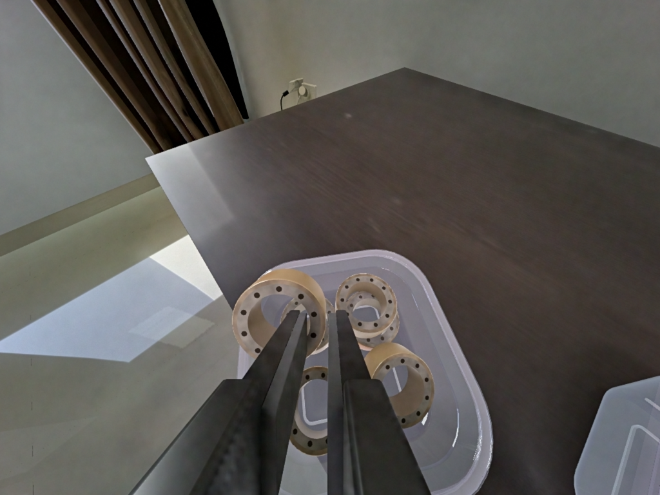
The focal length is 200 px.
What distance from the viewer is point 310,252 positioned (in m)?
0.20

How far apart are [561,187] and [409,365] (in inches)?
12.53

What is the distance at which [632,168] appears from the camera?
271mm

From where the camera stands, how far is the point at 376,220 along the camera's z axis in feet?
0.72

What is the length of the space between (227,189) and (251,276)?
0.433 feet

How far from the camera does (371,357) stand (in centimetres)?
12.3

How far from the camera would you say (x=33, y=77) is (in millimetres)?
811

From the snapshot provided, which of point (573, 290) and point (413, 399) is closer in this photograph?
point (413, 399)

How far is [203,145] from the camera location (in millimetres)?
303

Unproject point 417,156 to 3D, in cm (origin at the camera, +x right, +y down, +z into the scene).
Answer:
(12.9, -13.4, 28.7)

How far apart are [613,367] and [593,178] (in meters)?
0.26

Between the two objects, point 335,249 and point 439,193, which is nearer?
point 335,249

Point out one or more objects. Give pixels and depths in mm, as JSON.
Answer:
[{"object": "beige tape roll", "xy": [301, 289], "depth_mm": 84}]

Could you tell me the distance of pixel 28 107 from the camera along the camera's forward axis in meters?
0.84

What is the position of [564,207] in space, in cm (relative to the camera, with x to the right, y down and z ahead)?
(27.6, -4.7, 23.0)

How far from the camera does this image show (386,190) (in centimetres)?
24.7

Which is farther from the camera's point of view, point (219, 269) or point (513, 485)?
point (219, 269)

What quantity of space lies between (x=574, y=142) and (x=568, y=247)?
0.795 feet
